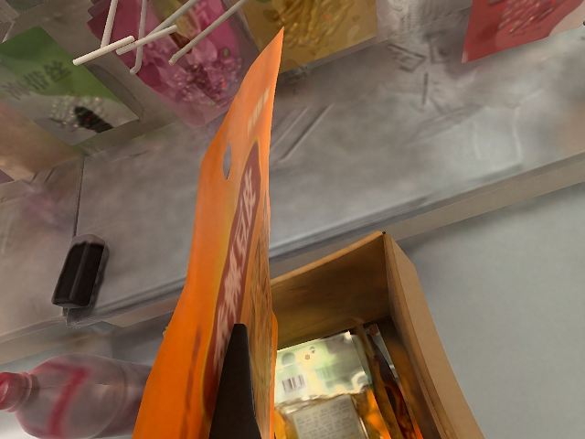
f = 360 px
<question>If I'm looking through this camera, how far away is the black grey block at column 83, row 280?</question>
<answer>Its depth is about 0.534 meters.</answer>
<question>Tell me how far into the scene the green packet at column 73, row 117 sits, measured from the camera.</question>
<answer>0.499 meters from the camera.</answer>
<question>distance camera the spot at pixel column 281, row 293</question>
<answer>It's about 0.353 meters away.</answer>
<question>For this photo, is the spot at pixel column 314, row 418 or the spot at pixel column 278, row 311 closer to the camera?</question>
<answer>The spot at pixel column 278, row 311 is nearer.</answer>
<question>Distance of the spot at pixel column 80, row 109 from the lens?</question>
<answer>About 0.489 meters.</answer>
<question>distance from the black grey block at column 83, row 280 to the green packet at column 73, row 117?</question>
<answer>About 0.237 meters.</answer>
